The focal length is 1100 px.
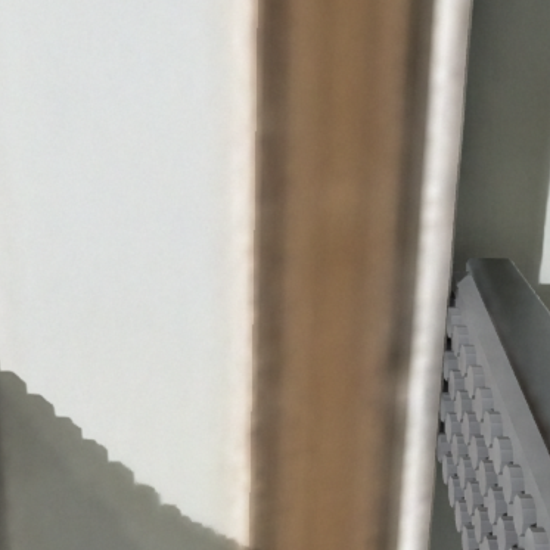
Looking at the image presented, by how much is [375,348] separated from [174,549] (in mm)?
31

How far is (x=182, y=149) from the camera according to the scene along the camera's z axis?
0.10 metres

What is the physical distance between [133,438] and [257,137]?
0.03m

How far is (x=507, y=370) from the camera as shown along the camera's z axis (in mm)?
100

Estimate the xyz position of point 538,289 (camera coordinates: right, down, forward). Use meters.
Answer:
(0.035, 0.002, 0.146)

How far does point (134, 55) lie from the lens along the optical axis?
9.6cm

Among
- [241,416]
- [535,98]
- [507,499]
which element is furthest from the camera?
[535,98]

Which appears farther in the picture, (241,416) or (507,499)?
(241,416)

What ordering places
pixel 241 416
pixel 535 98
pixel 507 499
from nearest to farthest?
pixel 507 499 < pixel 241 416 < pixel 535 98

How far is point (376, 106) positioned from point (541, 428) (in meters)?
0.03

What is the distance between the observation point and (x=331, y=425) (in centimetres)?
11.6

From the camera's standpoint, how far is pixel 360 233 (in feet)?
0.35

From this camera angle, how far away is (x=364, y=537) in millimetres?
124

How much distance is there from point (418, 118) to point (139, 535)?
2.07 inches

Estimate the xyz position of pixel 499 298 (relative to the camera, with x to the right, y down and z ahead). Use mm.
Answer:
(23, 2, 111)

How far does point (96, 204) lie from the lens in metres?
0.10

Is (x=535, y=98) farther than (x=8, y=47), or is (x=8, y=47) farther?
(x=535, y=98)

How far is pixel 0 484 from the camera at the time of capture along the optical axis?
114mm

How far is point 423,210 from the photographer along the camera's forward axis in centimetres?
10.9

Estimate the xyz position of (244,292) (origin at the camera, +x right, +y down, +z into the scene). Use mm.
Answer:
(-3, 2, 106)

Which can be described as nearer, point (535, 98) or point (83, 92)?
point (83, 92)

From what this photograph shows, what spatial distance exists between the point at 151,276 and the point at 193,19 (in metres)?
0.03
